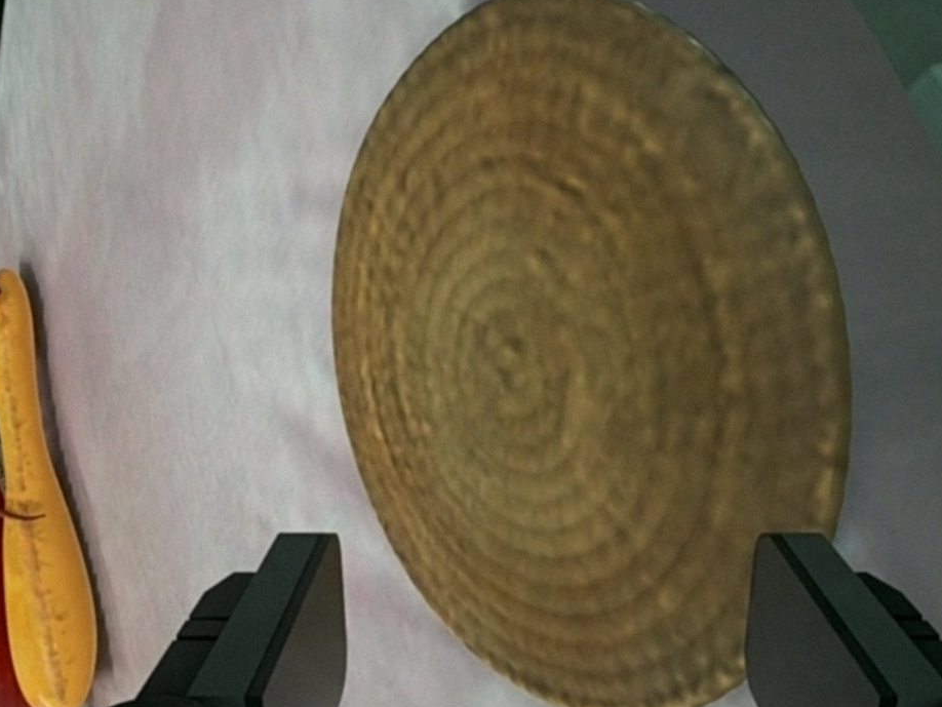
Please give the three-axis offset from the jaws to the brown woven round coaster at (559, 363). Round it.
1 centimeter right, 1 centimeter up and 9 centimeters forward, relative to the hand.
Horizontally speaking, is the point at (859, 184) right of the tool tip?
yep
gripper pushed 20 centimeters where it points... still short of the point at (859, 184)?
nope
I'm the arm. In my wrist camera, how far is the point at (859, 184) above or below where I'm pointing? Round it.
Approximately 4 centimeters up.
